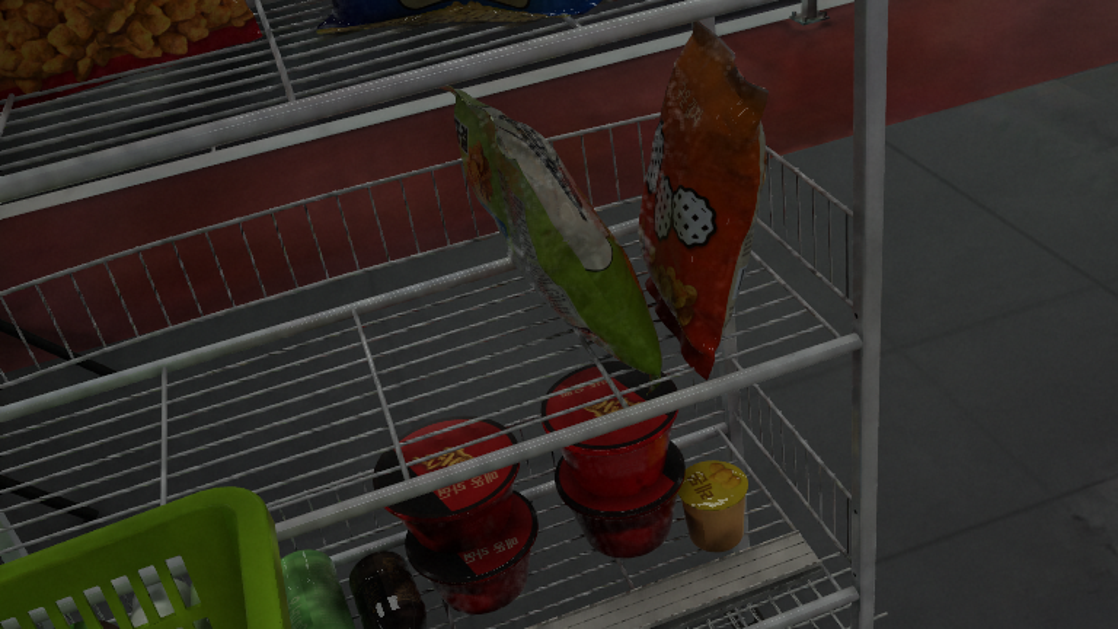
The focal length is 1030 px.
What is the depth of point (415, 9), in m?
0.636
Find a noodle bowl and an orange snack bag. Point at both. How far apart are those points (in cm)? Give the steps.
Noodle bowl: pixel (612, 533), depth: about 92.9 cm
Orange snack bag: pixel (706, 194), depth: about 69.4 cm
Offset across the image: about 28.3 cm
Depth offset = 92.9 - 69.4 = 23.5 cm
Total distance = sqrt(offset across the image^2 + depth offset^2) = sqrt(28.3^2 + 23.5^2) = 36.8 cm
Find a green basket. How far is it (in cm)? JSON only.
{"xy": [207, 524], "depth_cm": 47.0}
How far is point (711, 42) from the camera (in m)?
0.724
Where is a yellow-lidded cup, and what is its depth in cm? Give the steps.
Pixel: (709, 494)
Edges: (706, 551), (715, 460)
Size in the image = sqrt((715 - 706)^2 + (551 - 460)^2) = 91 px
True size: about 8.4 cm
Distance from the camera = focal length * true size / size in the image = 1030 * 8.4 / 91 = 95.1 cm
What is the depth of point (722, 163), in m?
0.675
